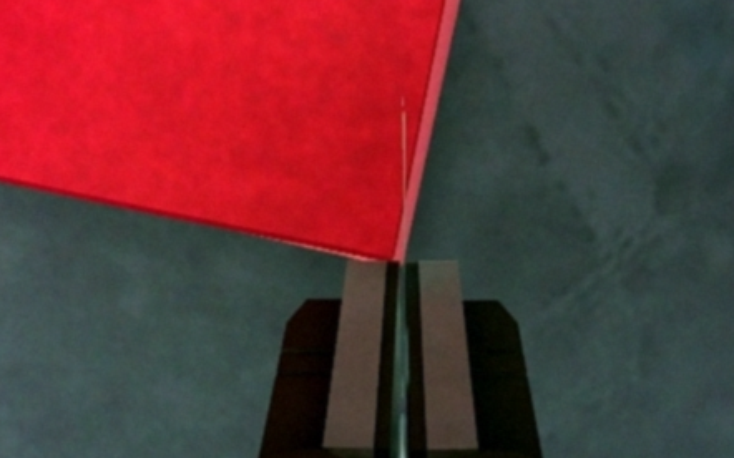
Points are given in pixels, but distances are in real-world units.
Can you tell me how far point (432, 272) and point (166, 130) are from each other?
58 mm

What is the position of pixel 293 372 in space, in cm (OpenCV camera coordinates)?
(-0.8, 1.6, 11.2)

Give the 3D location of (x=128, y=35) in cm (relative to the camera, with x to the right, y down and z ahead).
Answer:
(-3.7, -3.0, 15.4)

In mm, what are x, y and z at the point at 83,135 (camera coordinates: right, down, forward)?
(-45, -15, 159)

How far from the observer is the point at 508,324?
0.388 feet

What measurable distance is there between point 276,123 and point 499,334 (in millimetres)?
59

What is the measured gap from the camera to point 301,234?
0.535ft

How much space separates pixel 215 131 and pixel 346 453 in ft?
0.251

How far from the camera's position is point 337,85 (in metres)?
0.156

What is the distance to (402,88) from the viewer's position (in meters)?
0.156

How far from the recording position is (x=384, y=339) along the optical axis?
11.0cm

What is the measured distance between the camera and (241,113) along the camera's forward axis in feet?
0.516

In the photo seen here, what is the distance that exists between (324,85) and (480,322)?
2.14 inches

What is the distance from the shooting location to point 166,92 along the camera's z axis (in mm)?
157

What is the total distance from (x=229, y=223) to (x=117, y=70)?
3.0 centimetres

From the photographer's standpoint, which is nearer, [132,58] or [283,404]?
[283,404]

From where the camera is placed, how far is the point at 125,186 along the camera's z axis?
0.528 feet

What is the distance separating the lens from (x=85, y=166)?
160mm

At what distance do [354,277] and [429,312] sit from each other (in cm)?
1.2
